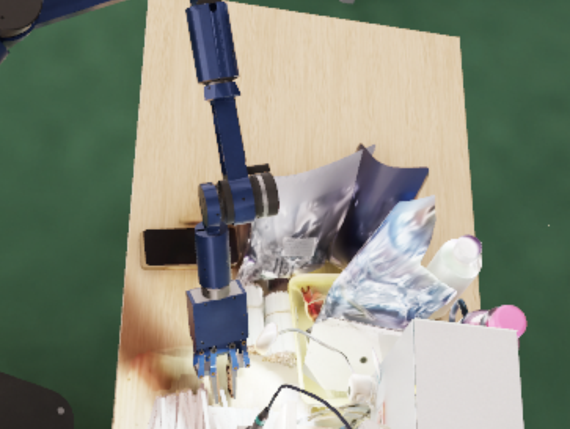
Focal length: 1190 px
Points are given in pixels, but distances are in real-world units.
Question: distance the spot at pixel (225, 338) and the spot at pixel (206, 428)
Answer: 0.15 m

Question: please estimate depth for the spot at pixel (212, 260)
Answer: 1.68 m

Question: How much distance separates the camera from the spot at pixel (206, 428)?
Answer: 1.80 m

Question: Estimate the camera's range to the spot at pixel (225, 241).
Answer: 1.67 m

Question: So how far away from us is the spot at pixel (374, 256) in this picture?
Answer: 1.82 m

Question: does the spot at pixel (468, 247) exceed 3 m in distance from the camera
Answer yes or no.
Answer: no

